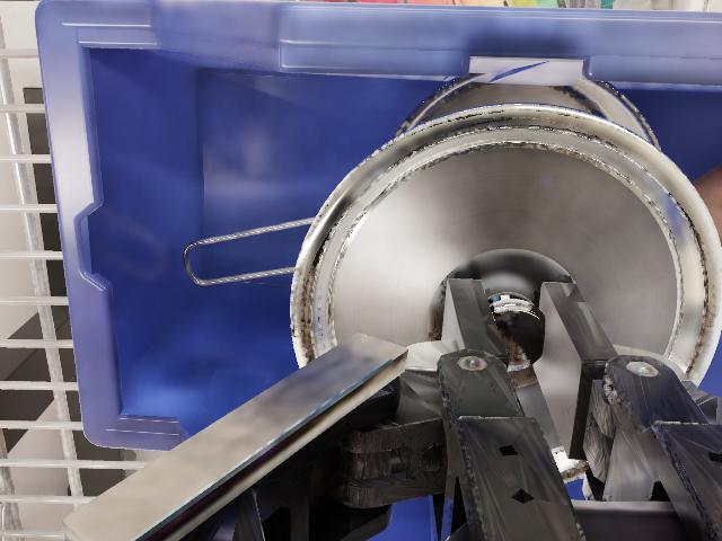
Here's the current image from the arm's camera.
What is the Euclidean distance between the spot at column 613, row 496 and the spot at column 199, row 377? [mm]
165
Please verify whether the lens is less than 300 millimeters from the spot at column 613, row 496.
Yes
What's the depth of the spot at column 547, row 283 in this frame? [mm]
165
